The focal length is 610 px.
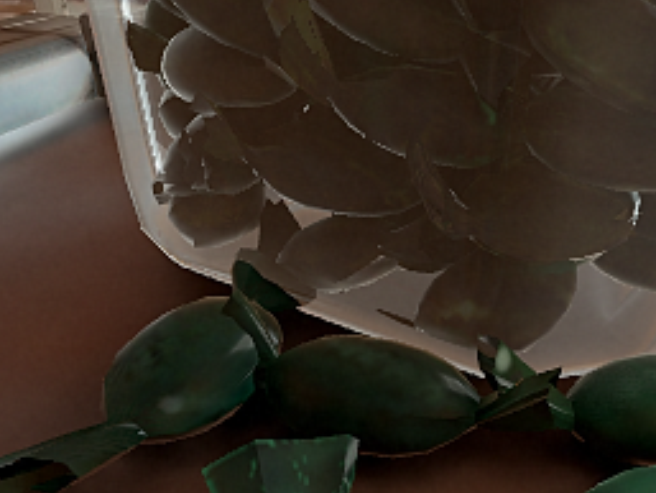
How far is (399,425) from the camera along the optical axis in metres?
0.070

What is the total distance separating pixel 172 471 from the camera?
3.14 inches

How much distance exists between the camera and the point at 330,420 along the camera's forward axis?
7.3 cm

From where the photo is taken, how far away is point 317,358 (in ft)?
0.257

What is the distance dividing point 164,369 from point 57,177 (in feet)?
0.346

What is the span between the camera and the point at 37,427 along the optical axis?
90 mm

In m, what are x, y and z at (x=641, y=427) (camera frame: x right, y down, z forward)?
(0.038, 0.022, 0.064)

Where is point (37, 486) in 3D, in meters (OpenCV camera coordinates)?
(-0.026, 0.025, 0.072)

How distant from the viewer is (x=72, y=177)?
17.4cm

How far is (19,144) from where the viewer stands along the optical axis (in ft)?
0.646

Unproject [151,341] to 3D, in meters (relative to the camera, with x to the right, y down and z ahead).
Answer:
(-0.018, 0.012, 0.085)

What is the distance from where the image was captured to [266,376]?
8.3 centimetres

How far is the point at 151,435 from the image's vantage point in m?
0.077
